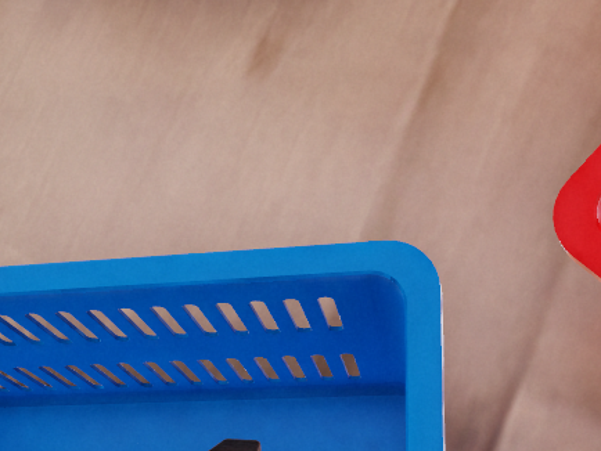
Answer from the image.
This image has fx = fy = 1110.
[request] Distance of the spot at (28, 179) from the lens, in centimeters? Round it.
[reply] approx. 29 centimeters
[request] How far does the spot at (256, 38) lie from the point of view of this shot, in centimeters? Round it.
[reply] approx. 28 centimeters
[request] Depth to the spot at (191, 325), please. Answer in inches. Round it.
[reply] approx. 8 inches
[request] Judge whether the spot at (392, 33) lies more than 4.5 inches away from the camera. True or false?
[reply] true
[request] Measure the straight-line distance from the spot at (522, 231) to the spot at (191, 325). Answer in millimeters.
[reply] approx. 80 millimeters
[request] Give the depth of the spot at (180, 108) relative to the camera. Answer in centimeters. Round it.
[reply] approx. 28 centimeters
